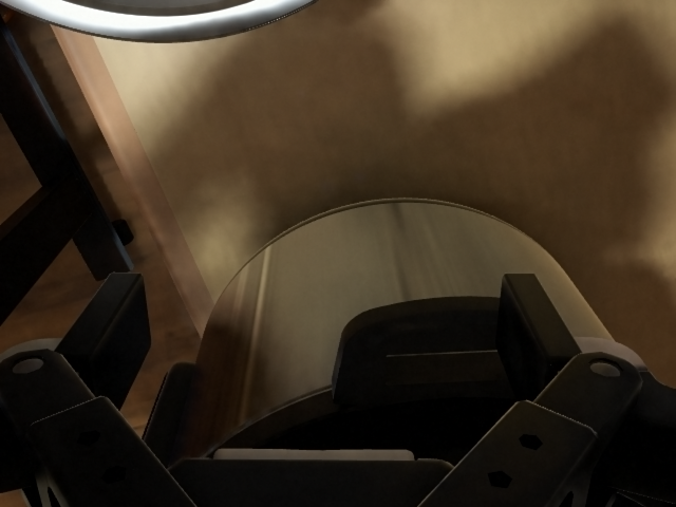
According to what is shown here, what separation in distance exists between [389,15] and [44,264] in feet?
2.49

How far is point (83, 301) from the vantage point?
4.408 ft

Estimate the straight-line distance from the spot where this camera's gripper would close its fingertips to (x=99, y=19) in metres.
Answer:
0.14

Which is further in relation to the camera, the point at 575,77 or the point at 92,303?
the point at 575,77

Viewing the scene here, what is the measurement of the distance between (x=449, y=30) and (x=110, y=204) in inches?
39.61

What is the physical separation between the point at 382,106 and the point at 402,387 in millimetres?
229

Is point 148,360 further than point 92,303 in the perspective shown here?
Yes

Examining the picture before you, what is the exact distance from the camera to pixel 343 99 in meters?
0.40

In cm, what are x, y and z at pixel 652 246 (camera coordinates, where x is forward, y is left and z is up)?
(45.4, -22.5, 0.5)

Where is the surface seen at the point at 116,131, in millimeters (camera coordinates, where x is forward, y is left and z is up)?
(407, 142, 78)

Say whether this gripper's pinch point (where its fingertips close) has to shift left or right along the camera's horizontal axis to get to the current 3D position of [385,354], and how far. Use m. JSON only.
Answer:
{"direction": "right", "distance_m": 0.020}

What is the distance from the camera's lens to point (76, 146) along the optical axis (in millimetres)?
1192

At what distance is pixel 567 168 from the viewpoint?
42.5cm

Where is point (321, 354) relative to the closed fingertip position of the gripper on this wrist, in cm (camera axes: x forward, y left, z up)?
(9.5, 0.3, -3.4)

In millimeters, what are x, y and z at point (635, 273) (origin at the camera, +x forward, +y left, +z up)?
(463, -217, -14)

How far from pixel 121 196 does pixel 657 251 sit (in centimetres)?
102.6

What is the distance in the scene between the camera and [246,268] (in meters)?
0.39

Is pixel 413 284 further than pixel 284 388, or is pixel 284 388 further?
pixel 413 284

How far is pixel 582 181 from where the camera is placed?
1.409 ft

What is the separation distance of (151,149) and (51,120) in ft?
2.57

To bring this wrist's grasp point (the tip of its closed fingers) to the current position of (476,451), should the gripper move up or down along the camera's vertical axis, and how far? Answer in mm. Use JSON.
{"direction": "down", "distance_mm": 19}

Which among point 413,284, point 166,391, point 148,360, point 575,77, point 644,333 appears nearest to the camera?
point 413,284

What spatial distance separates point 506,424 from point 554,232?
38.2 cm

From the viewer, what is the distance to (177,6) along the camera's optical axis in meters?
0.23

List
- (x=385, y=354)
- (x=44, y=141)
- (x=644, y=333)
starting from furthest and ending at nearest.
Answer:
1. (x=44, y=141)
2. (x=644, y=333)
3. (x=385, y=354)

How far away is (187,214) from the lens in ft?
1.42

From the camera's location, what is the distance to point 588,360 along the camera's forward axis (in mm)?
110
